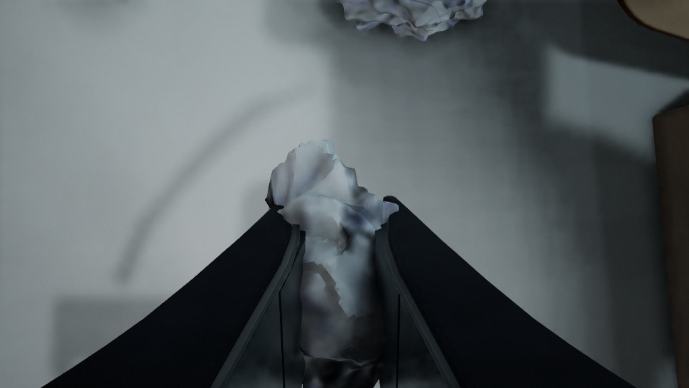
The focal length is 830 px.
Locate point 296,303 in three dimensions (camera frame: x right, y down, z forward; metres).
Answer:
(-0.006, 0.013, 0.101)

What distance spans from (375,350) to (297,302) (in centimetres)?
1.2

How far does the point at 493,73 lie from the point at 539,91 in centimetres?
1.3

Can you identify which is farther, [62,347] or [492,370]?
[62,347]

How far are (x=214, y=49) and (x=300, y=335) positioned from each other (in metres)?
0.127

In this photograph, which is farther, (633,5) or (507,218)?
(507,218)

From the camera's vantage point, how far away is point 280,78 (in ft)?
0.712

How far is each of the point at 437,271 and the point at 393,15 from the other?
0.116 meters

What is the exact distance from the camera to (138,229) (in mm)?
217

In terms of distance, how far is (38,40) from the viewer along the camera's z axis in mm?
217

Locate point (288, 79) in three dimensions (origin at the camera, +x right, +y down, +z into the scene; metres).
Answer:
(-0.015, -0.030, 0.217)

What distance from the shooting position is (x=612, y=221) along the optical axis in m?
0.217

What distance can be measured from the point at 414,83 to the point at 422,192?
0.094 feet

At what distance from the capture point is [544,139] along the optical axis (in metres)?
0.217

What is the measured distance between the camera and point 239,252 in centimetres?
9.9

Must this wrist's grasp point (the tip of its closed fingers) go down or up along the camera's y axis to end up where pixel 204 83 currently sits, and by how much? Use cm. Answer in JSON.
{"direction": "up", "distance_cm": 3.4}

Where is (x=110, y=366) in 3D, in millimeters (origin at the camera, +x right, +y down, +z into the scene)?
(-21, 15, 74)

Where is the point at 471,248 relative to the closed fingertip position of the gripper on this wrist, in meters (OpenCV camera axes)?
(0.033, 0.009, 0.094)

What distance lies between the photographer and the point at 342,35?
0.217 m

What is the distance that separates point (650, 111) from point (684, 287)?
0.153ft

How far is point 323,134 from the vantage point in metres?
0.217

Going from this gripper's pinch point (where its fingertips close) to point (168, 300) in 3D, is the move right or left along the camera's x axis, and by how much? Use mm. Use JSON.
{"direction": "left", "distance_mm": 18}

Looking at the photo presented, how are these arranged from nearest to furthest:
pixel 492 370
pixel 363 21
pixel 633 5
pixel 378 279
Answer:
pixel 492 370 < pixel 378 279 < pixel 633 5 < pixel 363 21

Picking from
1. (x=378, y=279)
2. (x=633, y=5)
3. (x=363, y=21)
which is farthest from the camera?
(x=363, y=21)

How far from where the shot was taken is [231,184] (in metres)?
0.217

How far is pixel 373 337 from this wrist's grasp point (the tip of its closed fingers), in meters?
0.024

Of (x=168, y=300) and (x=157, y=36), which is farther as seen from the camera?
(x=157, y=36)
